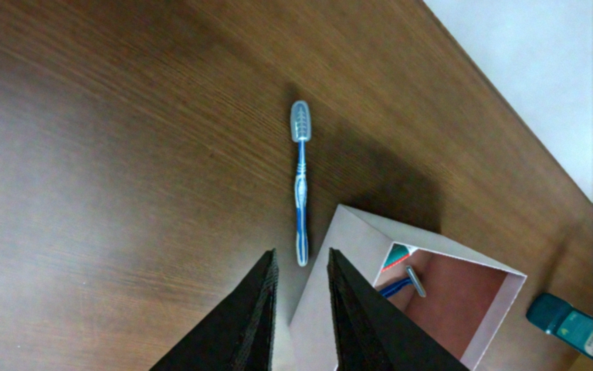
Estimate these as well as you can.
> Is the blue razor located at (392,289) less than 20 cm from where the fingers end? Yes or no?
no
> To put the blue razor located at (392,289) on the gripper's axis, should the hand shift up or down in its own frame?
For pointing at the blue razor located at (392,289), the required vertical shift in the gripper's frame is down.
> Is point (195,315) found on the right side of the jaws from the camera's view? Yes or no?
no
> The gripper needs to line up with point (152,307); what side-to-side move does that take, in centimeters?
Roughly 16.2 cm left for point (152,307).
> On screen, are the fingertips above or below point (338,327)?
The fingertips appear above point (338,327) in the photo.
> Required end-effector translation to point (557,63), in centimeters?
To get to point (557,63): 26.4 cm right, 10.7 cm up and 15.4 cm forward.
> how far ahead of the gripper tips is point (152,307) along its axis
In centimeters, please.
About 5.4 cm.
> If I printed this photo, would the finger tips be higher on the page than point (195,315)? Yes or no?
Yes.
